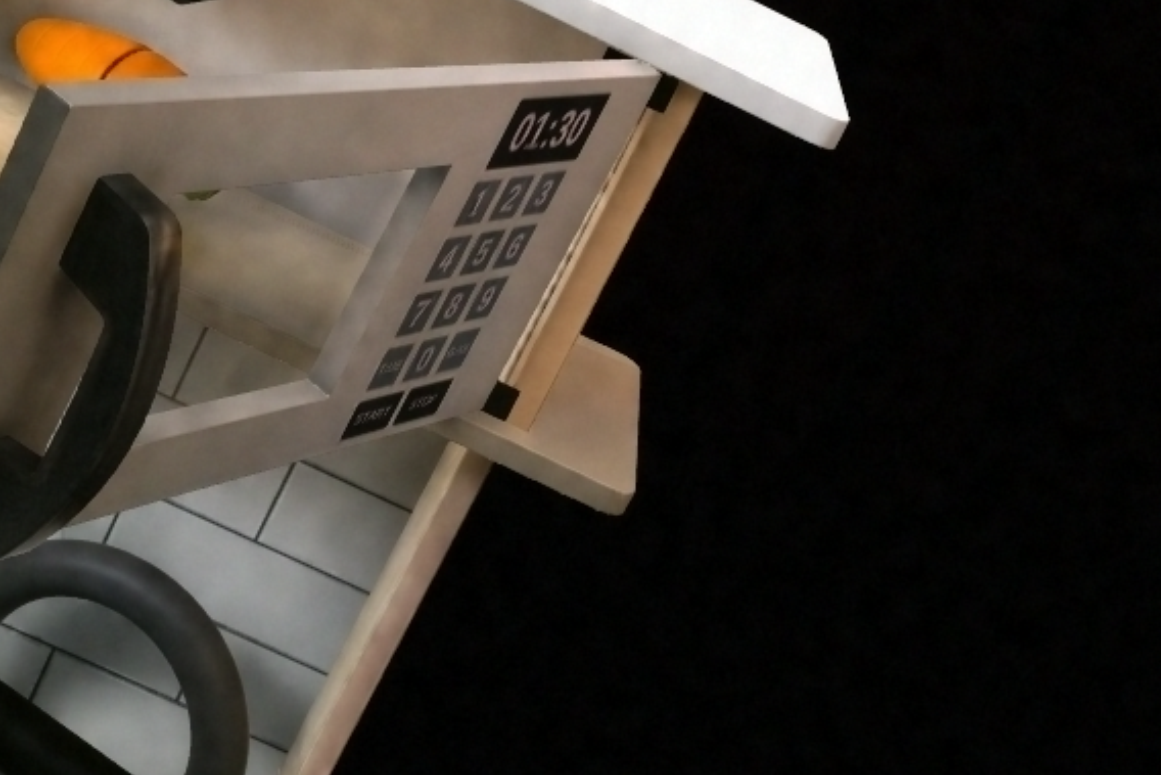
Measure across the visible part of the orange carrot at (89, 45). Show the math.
Actual span ≈ 4.2 cm
Edge pixels: (18, 55), (135, 40)
Span in pixels = sqrt((135 - 18)^2 + (55 - 40)^2) = 118 px
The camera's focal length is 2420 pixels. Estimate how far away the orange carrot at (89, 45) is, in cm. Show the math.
Depth = focal length * actual span / span in pixels = 2420 * 4.2 / 118 = 86.1 cm
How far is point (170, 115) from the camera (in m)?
0.516
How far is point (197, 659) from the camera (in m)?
0.827
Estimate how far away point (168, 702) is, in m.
0.904
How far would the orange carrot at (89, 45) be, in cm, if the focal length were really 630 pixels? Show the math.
Depth = focal length * actual span / span in pixels = 630 * 4.2 / 118 = 22.4 cm
